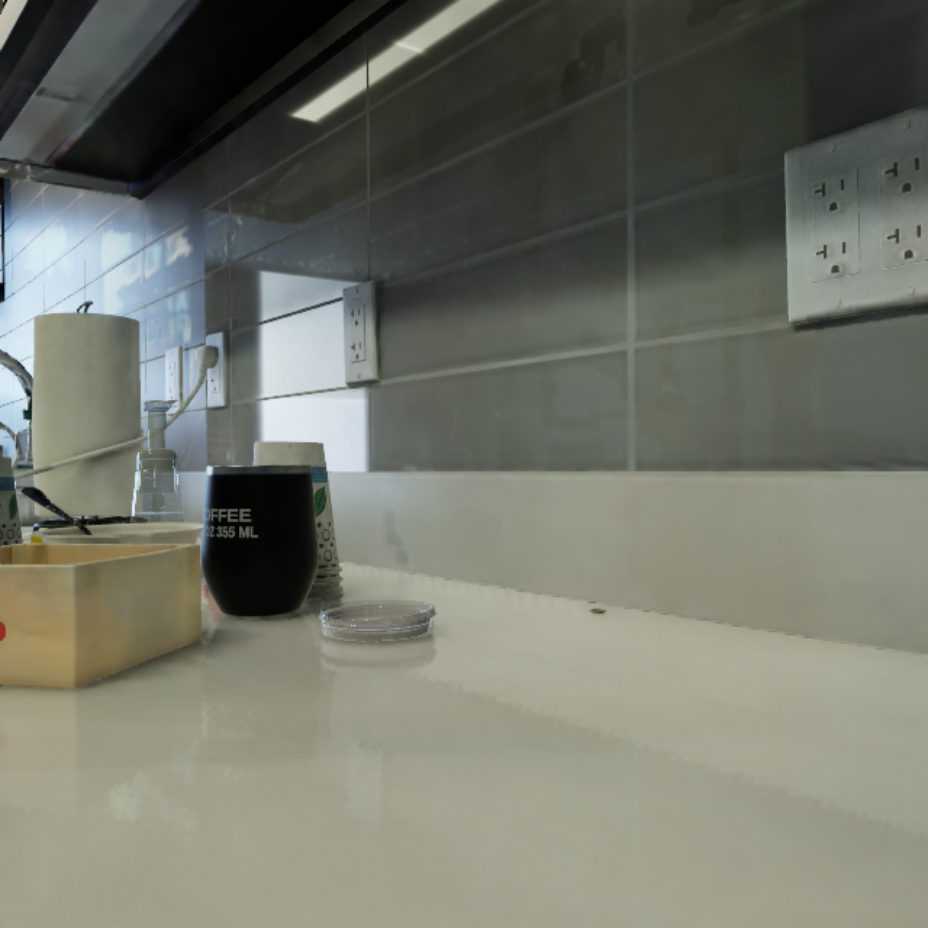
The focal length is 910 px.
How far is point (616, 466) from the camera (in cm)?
73.7
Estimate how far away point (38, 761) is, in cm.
35.7
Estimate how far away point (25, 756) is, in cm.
36.4
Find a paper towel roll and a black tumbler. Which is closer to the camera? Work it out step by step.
Paper towel roll: pixel (65, 377), depth: about 124.9 cm
Black tumbler: pixel (277, 509), depth: about 67.5 cm
Depths: 67.5 < 124.9
Closer to the camera: black tumbler
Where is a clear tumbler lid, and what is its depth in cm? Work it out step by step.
Position in the image: (419, 615)
Edge pixels: (321, 621), (433, 621)
Apparent size = 433 - 321 = 112 px
Real size: about 7.5 cm
Distance from the camera = focal length * real size / apparent size = 910 * 7.5 / 112 = 60.9 cm
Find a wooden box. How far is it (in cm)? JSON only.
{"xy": [74, 637], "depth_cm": 47.4}
